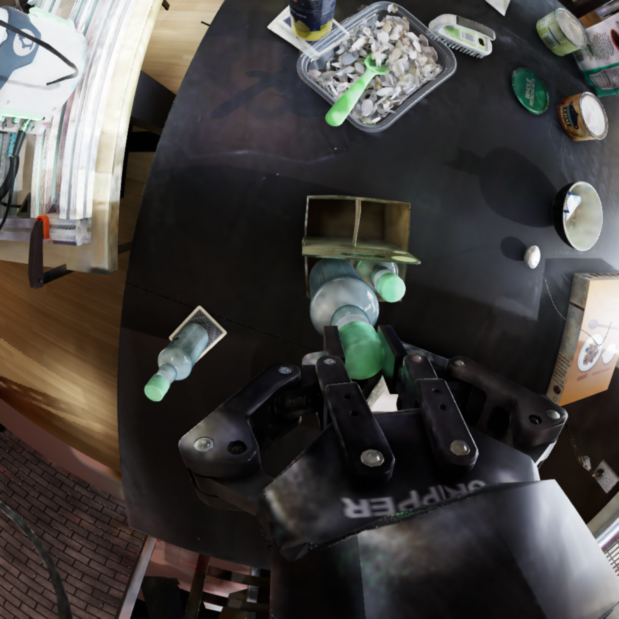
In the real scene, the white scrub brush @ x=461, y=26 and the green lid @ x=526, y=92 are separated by 168mm, point to point.
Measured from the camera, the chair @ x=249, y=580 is 922mm away.
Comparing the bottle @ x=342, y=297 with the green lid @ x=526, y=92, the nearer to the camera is the bottle.
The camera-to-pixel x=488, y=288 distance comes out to 446mm.
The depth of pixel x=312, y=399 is 124mm.
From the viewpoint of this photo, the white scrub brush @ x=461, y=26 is 252mm away.
